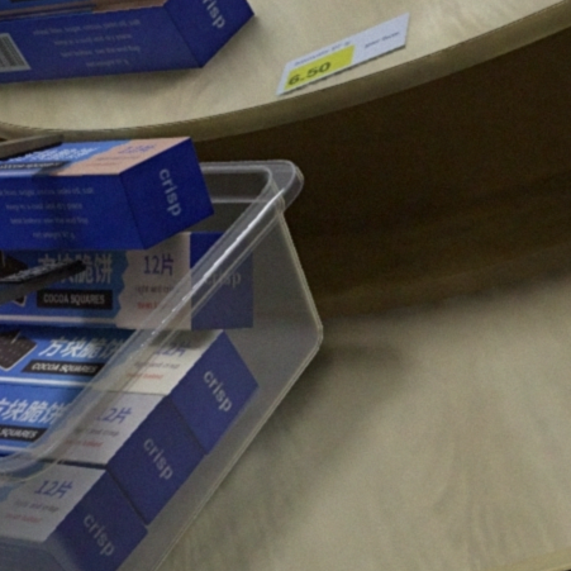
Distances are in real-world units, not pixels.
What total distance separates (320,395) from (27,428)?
0.554 feet

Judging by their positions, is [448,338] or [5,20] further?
[5,20]

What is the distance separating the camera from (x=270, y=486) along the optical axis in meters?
1.256

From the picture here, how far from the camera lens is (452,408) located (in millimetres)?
1230

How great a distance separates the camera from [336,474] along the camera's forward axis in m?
1.235

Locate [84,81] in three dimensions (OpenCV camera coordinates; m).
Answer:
(-0.125, -0.126, 1.438)

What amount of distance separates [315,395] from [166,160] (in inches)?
6.15

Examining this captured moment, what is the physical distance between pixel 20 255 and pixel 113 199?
14.4 cm

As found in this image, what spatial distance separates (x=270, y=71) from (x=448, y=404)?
219 mm

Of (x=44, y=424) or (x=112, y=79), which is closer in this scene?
(x=44, y=424)

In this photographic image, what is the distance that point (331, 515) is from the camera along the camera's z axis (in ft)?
3.956

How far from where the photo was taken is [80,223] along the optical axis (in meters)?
1.317

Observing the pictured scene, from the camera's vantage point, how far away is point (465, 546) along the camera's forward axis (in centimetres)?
112.9

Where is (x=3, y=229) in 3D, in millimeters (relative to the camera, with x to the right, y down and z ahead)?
(-167, -33, 1377)

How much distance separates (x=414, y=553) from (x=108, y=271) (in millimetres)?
296

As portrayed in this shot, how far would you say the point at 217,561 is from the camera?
1224 mm

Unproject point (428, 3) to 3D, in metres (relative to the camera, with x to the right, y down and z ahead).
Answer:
(0.079, -0.155, 1.277)

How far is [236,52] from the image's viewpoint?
135.6 centimetres

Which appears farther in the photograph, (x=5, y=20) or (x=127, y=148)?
(x=5, y=20)

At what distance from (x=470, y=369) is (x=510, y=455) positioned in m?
0.092

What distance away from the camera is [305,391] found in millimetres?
1317
